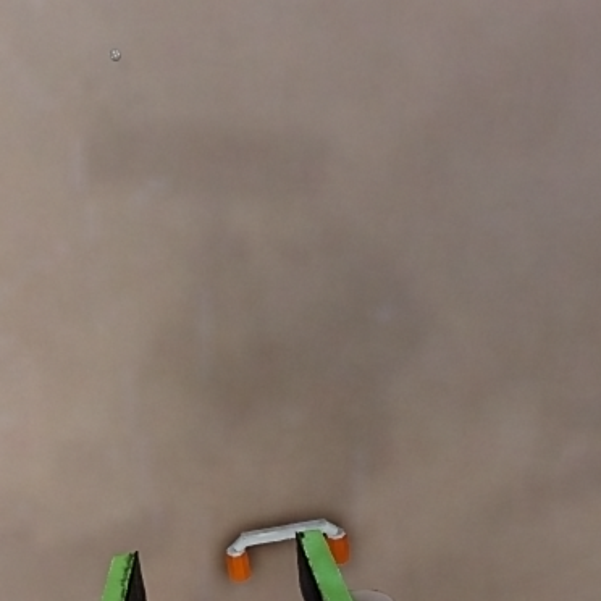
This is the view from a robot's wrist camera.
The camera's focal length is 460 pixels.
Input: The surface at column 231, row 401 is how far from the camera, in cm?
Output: 18.5
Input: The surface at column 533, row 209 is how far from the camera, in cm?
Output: 20.8
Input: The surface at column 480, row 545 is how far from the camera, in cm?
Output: 21.9
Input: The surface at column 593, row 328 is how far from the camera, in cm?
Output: 22.0
